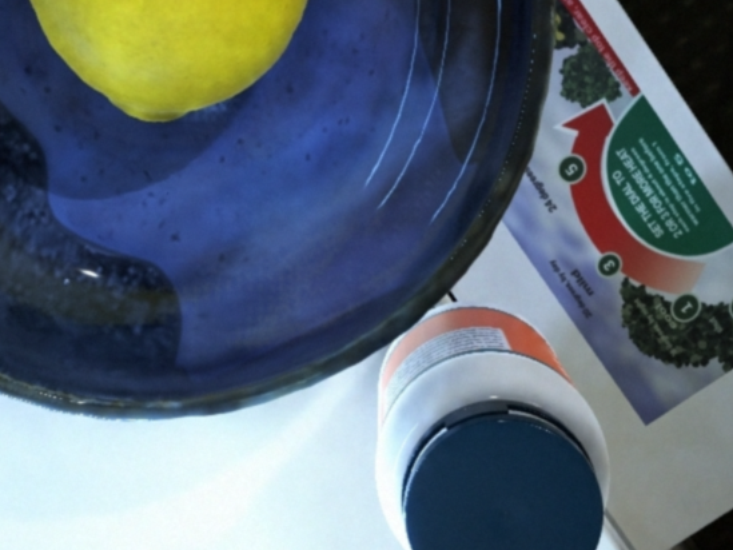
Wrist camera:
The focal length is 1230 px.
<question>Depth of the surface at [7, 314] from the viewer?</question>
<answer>30.4 centimetres from the camera.</answer>
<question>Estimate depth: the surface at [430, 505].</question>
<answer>About 23.9 centimetres.</answer>
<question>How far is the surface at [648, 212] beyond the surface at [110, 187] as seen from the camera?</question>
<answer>It's 17.6 centimetres farther away.</answer>
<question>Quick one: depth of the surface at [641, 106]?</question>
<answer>Somewhere near 49.2 centimetres.</answer>
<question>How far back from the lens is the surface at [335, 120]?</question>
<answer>That's 31.3 centimetres.</answer>
